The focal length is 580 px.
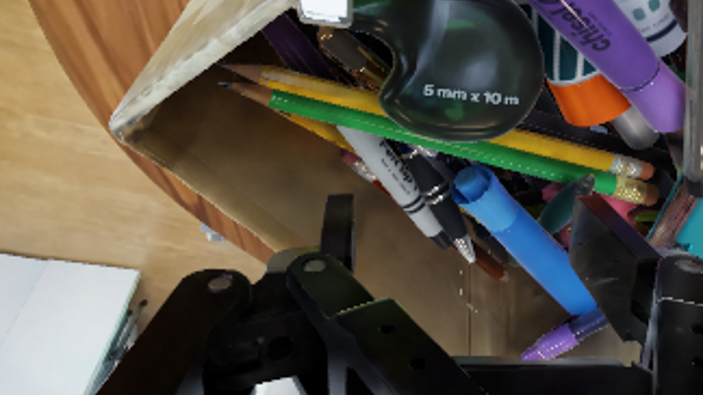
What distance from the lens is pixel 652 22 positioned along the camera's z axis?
0.17m

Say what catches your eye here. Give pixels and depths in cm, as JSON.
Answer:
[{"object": "blue marker", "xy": [530, 235], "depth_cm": 23.5}, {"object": "correction tape", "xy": [480, 81], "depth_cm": 17.9}, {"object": "yellow pencil", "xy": [339, 96], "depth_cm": 19.3}, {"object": "purple marker", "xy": [621, 44], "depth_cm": 16.1}]

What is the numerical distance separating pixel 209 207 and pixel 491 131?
0.24m

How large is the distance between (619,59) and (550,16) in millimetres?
26

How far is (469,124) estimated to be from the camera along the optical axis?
18.3cm

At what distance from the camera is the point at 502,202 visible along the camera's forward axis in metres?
0.22

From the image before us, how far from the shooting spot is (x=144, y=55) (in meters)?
0.29

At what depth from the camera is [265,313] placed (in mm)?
117

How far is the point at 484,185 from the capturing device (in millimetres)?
218

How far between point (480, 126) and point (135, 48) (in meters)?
0.18

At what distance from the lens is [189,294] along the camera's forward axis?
0.11 metres

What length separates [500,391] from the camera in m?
0.09

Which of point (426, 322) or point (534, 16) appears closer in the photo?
point (534, 16)

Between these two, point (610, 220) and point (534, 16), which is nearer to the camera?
point (610, 220)

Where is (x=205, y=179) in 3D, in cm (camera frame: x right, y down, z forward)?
(-4.6, -0.7, 18.5)

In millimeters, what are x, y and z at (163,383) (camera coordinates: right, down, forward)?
(-28, 27, 91)

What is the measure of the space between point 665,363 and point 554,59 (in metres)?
0.12
